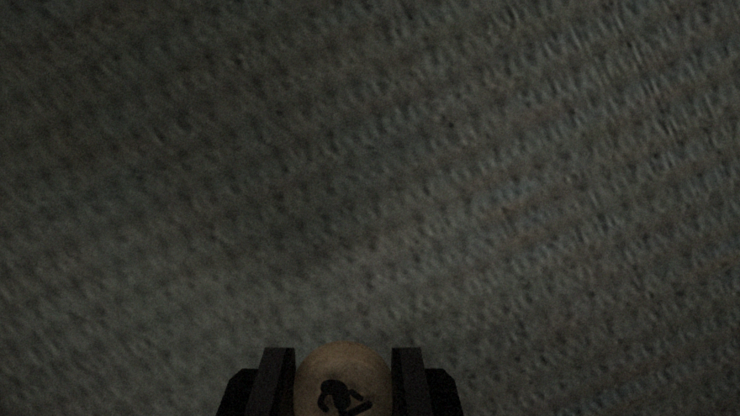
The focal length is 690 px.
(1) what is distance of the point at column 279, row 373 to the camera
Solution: 15.0 centimeters.
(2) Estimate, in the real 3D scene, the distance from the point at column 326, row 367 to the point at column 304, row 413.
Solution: 1.3 centimeters.
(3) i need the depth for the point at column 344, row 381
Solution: 16.0 centimeters.
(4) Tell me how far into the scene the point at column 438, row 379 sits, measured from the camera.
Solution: 15.5 centimeters.
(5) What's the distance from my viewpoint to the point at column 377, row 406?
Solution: 16.1 centimeters.
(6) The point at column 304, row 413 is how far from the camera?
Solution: 16.2 centimeters.
